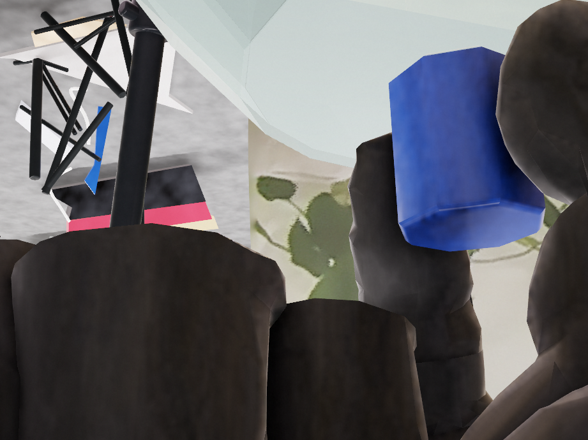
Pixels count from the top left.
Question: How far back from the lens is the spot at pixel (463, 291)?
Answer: about 12.5 centimeters

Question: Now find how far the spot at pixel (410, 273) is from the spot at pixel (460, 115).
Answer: about 3.1 centimeters

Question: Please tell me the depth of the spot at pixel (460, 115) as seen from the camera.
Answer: about 10.2 centimeters

